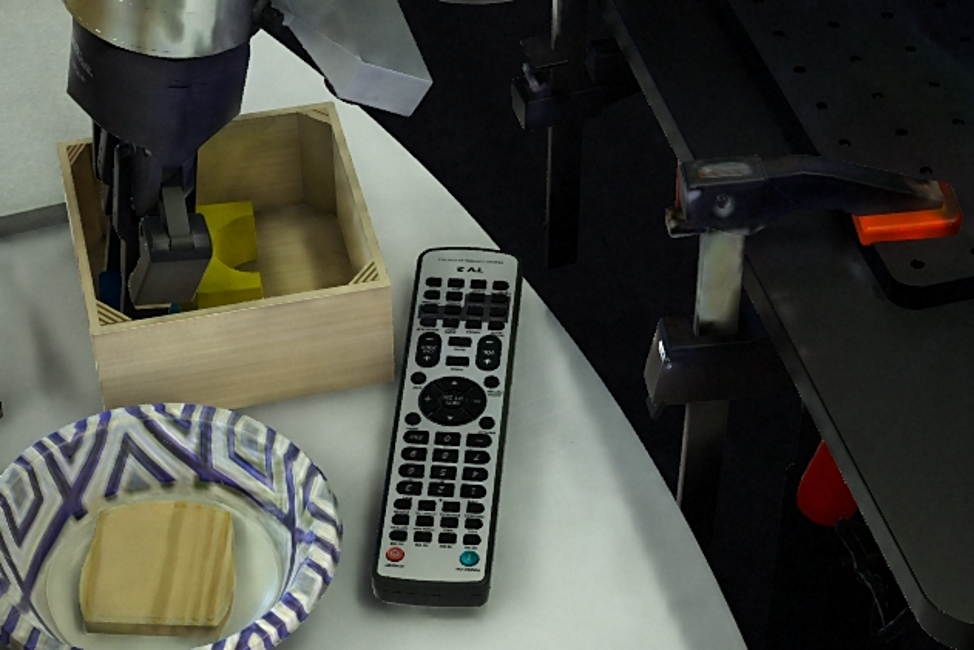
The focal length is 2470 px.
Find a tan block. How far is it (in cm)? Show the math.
Pixel: (145, 548)
Endpoints: (81, 565), (234, 570)
Size in the image = √((234 - 81)² + (570 - 565)²) = 153 px
True size ≈ 6.4 cm
Depth = focal length · true size / size in the image = 2470 · 6.4 / 153 = 103.3 cm
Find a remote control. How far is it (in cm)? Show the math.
Pixel: (476, 379)
Endpoints: (393, 421), (505, 433)
Size in the image = √((505 - 393)² + (433 - 421)²) = 113 px
True size ≈ 5.0 cm
Depth = focal length · true size / size in the image = 2470 · 5.0 / 113 = 109.3 cm
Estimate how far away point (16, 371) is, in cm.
113.5
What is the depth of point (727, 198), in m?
0.95
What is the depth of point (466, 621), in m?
1.04
